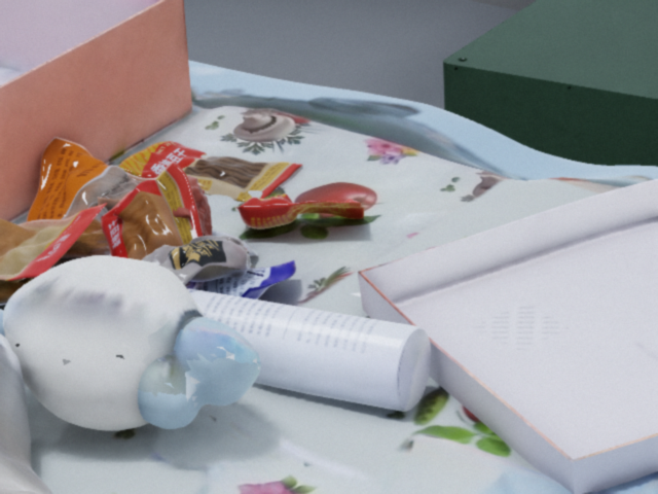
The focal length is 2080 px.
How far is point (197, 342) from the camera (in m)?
1.279
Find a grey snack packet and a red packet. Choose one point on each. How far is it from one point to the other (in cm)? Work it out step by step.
Grey snack packet: at (208, 267), depth ≈ 144.9 cm
Red packet: at (270, 207), depth ≈ 157.5 cm
Gap across the image ≈ 6.0 cm
Depth gap = 157.5 - 144.9 = 12.6 cm
Straight-line distance = √(gap across the image² + depth gap²) = √(6.0² + 12.6²) = 14.0 cm
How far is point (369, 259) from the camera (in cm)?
155.7
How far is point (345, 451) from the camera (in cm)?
130.6
